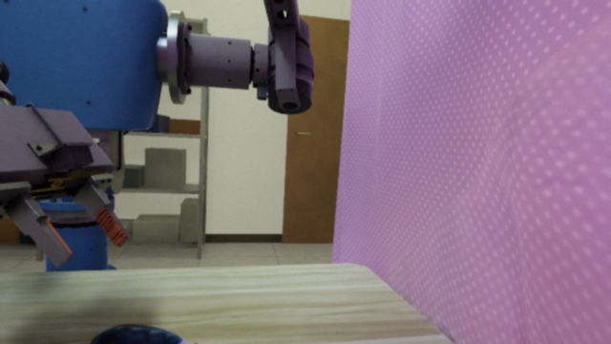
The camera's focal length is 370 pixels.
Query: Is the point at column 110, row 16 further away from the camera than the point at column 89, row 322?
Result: Yes.
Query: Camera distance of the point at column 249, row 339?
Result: 39.0 cm, roughly.
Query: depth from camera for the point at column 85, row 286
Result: 50.3 cm or so.
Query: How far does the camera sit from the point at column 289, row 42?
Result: 67.2 cm from the camera.
